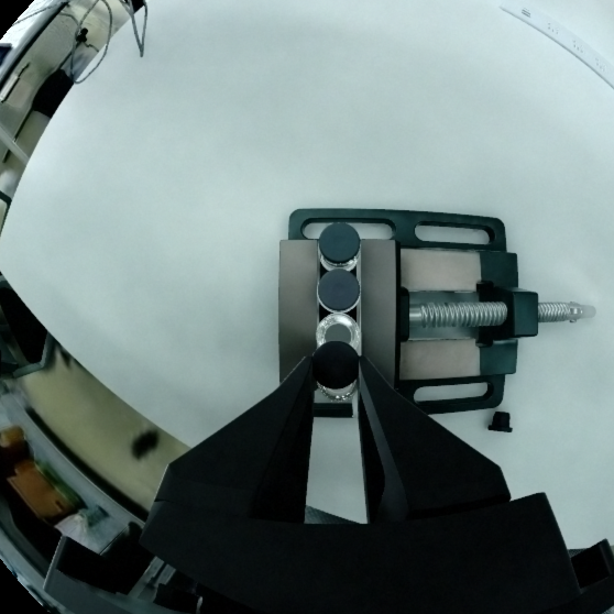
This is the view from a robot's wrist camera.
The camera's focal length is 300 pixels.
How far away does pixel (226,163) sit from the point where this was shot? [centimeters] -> ~20 centimeters
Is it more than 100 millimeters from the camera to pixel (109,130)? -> Yes
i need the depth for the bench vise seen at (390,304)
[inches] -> ~6 inches
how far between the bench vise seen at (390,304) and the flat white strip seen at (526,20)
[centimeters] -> ~41 centimeters
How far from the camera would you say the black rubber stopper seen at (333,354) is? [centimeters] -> ~11 centimeters
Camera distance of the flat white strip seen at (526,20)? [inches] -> ~6 inches
